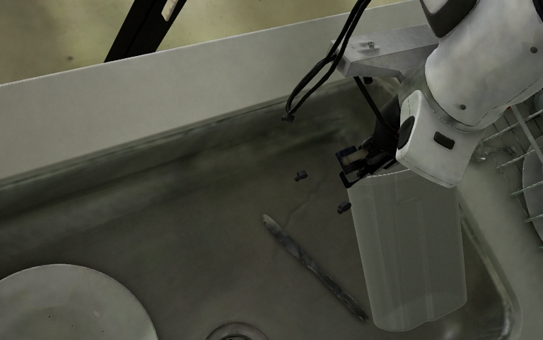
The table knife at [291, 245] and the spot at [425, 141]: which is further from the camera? the table knife at [291, 245]
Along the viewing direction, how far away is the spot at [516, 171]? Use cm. about 97.4 centimeters
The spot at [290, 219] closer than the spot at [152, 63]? no
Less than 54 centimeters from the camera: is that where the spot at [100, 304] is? no
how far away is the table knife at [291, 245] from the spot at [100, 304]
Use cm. about 28.8 centimeters
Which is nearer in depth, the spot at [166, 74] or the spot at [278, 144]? the spot at [166, 74]
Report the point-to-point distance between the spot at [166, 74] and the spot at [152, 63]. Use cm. about 2.0 centimeters
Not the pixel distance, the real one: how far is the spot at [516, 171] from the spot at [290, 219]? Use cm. about 37.2 centimeters
